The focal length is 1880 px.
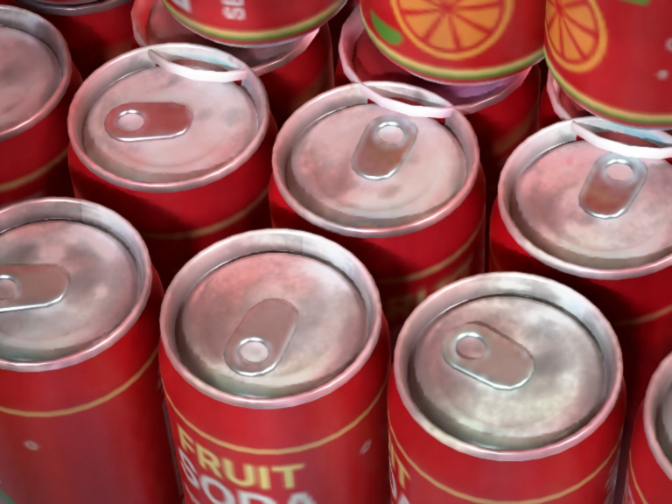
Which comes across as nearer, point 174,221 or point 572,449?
point 572,449

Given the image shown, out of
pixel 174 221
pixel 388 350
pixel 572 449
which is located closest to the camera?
pixel 572 449

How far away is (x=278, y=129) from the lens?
527 mm

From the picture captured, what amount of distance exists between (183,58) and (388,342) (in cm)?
10.9

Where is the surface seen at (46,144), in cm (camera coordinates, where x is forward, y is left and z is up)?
(50.8, 7.8, 2.9)

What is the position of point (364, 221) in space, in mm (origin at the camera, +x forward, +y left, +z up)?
(477, -7, 8)

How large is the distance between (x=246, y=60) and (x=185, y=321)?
0.091 metres

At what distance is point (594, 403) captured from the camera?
1.440 ft

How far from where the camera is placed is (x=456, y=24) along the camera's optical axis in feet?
1.571

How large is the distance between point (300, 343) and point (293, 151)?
0.064 m

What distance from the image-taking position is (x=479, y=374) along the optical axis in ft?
1.454

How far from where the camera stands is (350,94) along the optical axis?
19.85 inches

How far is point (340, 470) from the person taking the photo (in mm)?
465

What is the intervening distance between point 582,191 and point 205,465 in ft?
0.386

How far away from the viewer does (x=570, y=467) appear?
43.4 cm

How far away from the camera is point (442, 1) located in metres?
0.474

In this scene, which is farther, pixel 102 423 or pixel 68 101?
pixel 68 101

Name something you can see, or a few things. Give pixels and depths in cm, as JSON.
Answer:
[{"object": "can", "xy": [648, 152], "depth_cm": 48.3}]
